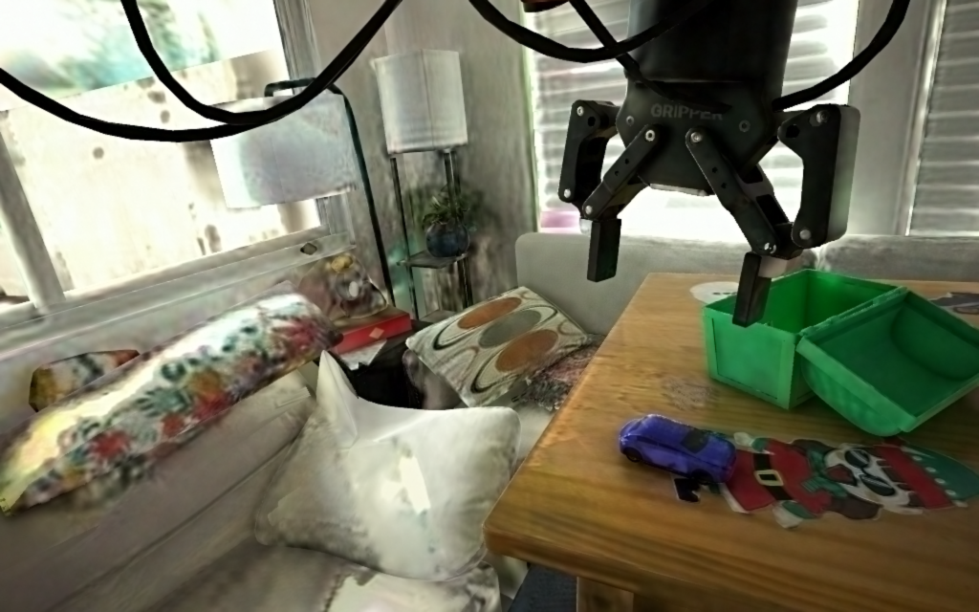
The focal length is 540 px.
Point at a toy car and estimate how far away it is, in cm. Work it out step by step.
Position in the image: (685, 449)
Edges: (670, 472), (686, 424)
Size in pixels = √((686 − 670)² + (472 − 424)²) = 51 px
True size ≈ 3.2 cm
Depth = focal length × true size / size in pixels = 540 × 3.2 / 51 = 33.9 cm
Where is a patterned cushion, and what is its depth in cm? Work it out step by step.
Position in the image: (488, 337)
Edges: (475, 304), (523, 381)
Size in pixels = √((523 − 475)² + (381 − 304)²) = 91 px
True size ≈ 26.6 cm
Depth = focal length × true size / size in pixels = 540 × 26.6 / 91 = 157.8 cm
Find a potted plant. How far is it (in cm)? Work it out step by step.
Position in the image: (438, 243)
Edges: (422, 220), (469, 244)
Size in pixels = √((469 − 422)² + (244 − 220)²) = 53 px
True size ≈ 20.7 cm
Depth = focal length × true size / size in pixels = 540 × 20.7 / 53 = 210.9 cm
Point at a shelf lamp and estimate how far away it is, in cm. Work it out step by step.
Position in the image: (415, 88)
Edges: (380, 105), (462, 95)
Size in pixels = √((462 − 380)² + (105 − 95)²) = 83 px
True size ≈ 29.5 cm
Depth = focal length × true size / size in pixels = 540 × 29.5 / 83 = 191.9 cm
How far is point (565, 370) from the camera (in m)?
1.527
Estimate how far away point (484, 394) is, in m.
1.368
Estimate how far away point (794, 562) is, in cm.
26.2
